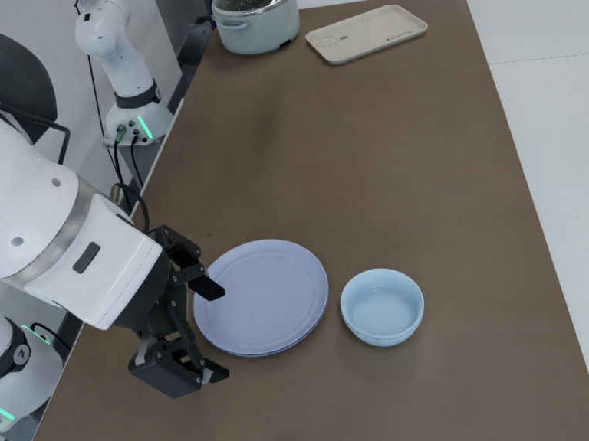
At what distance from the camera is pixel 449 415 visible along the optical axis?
636mm

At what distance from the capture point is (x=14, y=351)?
797mm

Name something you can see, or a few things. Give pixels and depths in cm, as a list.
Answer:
- lavender-blue plate (281, 293): 79.6 cm
- light blue bowl (389, 306): 74.6 cm
- light green pot (261, 33): 134.8 cm
- cream tray (367, 32): 138.4 cm

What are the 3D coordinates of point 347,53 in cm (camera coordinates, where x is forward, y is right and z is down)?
(132.3, 14.6, -46.3)

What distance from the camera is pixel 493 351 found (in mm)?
687

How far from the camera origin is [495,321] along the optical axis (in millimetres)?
716

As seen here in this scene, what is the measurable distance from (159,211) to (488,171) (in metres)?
0.67

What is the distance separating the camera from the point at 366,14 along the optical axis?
4.742 ft

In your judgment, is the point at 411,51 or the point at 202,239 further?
the point at 411,51

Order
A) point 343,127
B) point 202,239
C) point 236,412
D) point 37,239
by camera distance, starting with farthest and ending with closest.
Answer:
point 343,127, point 202,239, point 236,412, point 37,239

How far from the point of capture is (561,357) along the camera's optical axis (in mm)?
666

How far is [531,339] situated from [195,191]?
2.262 ft

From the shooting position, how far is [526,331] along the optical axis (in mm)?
699

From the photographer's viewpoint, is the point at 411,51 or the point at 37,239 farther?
the point at 411,51

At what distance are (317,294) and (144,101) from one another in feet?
2.78

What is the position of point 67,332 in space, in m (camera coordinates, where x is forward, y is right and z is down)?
(1.703, -0.823, 0.407)

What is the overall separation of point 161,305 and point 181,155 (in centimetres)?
78.9

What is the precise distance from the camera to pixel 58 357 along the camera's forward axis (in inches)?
36.00
